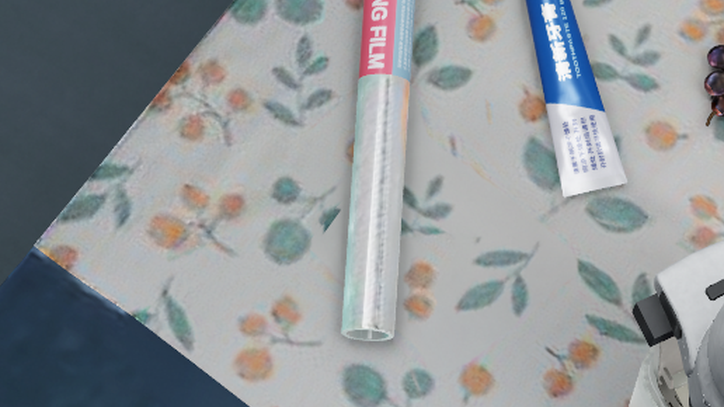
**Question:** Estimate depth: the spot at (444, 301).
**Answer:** It's roughly 1.97 meters from the lens.

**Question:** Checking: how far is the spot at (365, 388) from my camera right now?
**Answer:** 1.95 meters.

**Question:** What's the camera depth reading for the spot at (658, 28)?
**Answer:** Somewhere near 2.02 meters.

